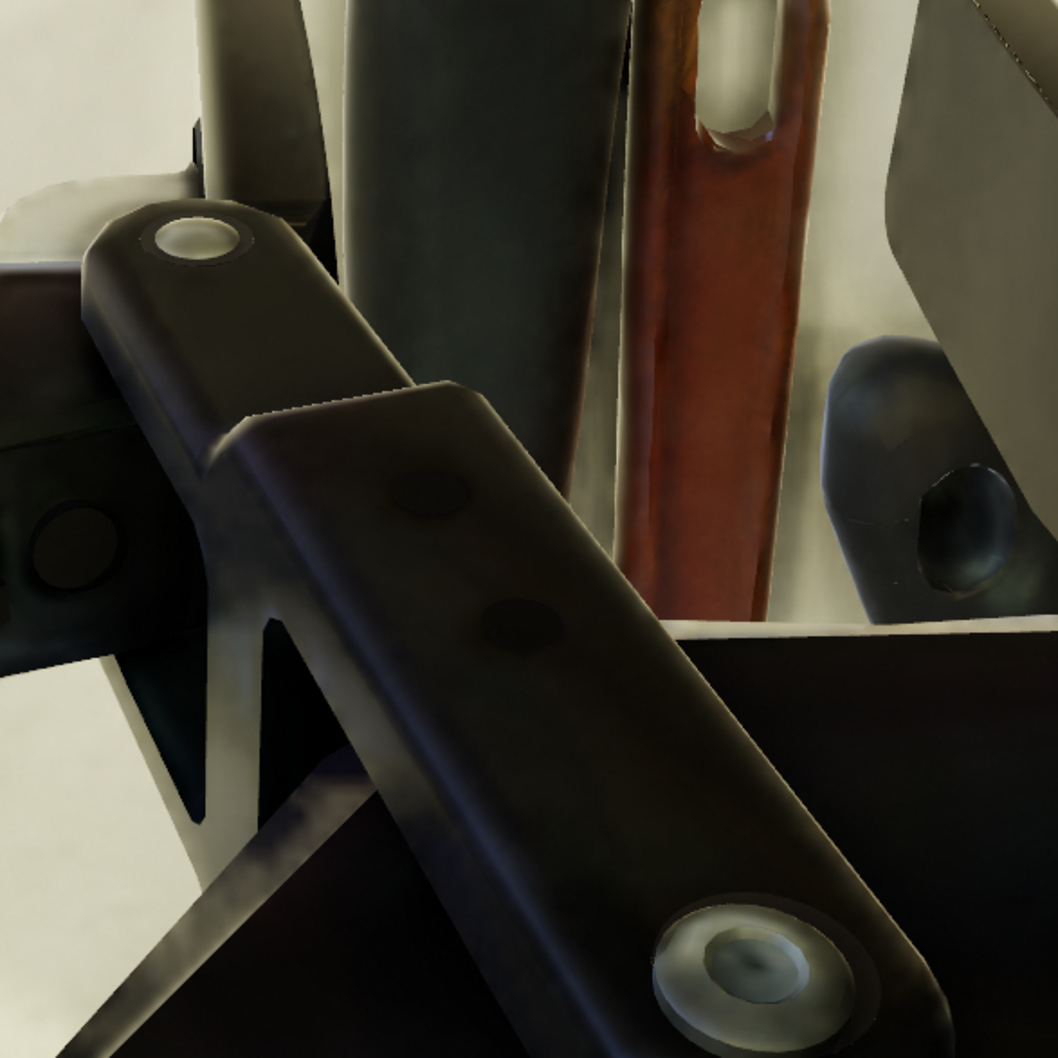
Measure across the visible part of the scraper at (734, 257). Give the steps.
Physical span ≈ 2.0 cm
Edge pixels: (621, 252), (803, 261)
Apparent span = √((803 - 621)² + (261 - 252)²) = 182 px
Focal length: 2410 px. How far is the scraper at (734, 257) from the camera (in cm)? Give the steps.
Depth = focal length × physical span / apparent span = 2410 × 2.0 / 182 = 26.5 cm
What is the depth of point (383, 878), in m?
0.088
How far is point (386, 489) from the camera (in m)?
0.097
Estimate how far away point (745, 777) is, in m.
0.083
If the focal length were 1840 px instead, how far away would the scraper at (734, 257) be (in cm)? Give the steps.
Depth = focal length × physical span / apparent span = 1840 × 2.0 / 182 = 20.2 cm
